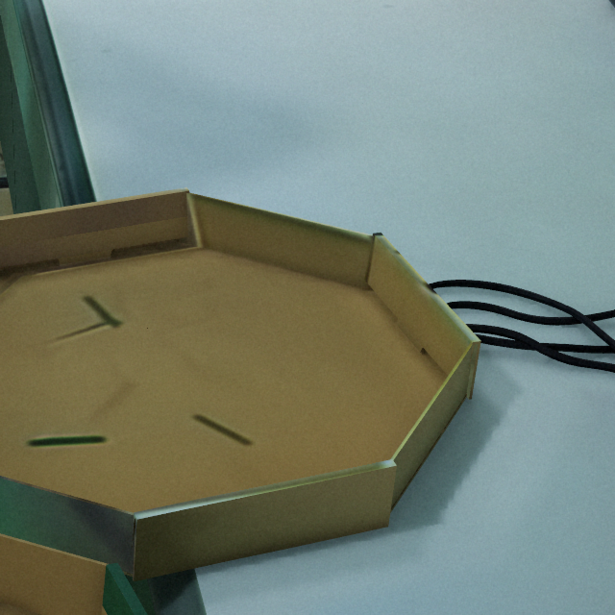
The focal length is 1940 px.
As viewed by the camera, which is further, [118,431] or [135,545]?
[118,431]

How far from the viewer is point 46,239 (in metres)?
1.155

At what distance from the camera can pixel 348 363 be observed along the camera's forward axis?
1.081m

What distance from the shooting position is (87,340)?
1.092m

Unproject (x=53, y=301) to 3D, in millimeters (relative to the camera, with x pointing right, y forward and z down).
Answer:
(-148, 1129, -4)

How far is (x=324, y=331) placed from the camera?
1.111 meters

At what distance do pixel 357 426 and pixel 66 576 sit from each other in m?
0.243

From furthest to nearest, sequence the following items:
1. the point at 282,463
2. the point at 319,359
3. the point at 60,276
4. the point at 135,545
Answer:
the point at 60,276 > the point at 319,359 > the point at 282,463 > the point at 135,545

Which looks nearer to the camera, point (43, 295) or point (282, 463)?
point (282, 463)

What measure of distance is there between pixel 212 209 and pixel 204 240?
23 millimetres

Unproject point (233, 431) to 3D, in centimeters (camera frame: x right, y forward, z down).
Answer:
(-3.9, 101.8, 6.5)

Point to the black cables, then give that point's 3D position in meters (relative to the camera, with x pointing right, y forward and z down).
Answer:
[507,287], at (0.120, 1.158, -0.012)

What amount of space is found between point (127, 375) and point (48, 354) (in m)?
0.049

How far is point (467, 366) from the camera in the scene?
1.041 m

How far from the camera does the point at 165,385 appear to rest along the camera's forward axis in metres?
1.054

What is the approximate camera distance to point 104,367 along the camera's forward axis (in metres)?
1.068

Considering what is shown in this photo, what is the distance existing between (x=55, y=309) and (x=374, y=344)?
18.6 centimetres

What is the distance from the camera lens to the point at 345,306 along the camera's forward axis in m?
1.137
